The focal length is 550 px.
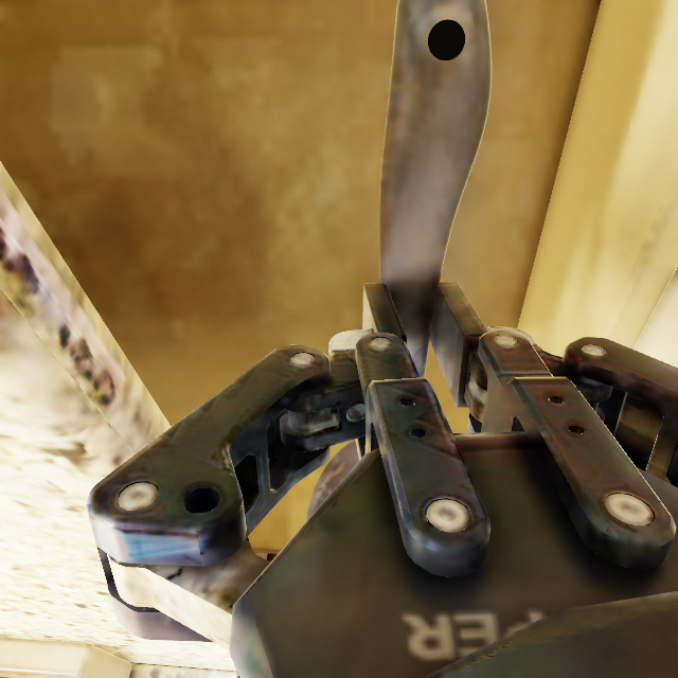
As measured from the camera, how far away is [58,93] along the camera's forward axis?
0.255 meters

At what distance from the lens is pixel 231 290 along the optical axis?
1.153 feet

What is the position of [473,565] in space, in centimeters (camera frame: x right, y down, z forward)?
(1.7, 2.9, 7.2)

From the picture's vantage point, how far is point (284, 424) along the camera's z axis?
0.127 meters

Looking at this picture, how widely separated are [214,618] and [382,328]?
0.078m

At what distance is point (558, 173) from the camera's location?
26.2cm

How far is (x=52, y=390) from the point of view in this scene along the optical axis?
0.387 ft

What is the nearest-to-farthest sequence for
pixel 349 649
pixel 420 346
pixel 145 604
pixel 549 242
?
pixel 349 649 < pixel 145 604 < pixel 420 346 < pixel 549 242

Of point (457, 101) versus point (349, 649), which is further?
point (457, 101)

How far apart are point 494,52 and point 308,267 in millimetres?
152

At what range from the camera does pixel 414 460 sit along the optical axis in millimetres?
84

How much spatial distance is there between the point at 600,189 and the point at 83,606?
30.0 cm

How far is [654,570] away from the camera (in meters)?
0.074

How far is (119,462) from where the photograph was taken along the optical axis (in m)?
0.145

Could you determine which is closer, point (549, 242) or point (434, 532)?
point (434, 532)

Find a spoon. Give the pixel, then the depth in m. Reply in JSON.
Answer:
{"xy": [438, 31], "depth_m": 0.127}

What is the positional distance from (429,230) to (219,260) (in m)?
0.202

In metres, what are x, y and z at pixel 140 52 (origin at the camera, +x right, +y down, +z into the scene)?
(-0.085, -0.123, 0.237)
